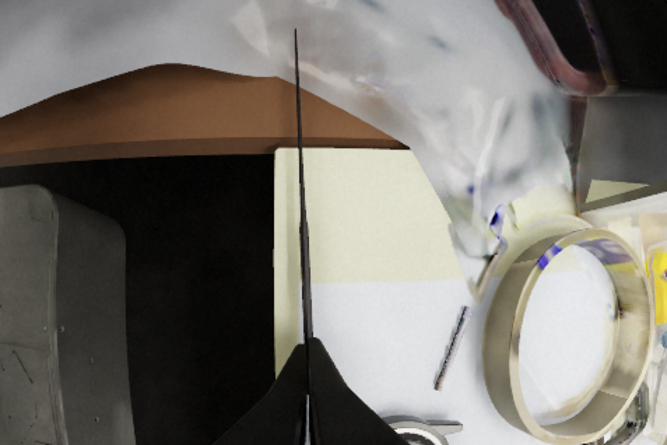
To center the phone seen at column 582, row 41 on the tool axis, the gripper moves 11.9 cm right and 10.8 cm up.
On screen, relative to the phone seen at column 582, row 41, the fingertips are lower.
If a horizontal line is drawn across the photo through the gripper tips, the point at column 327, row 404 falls below it.
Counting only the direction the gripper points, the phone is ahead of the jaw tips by 5.4 cm.
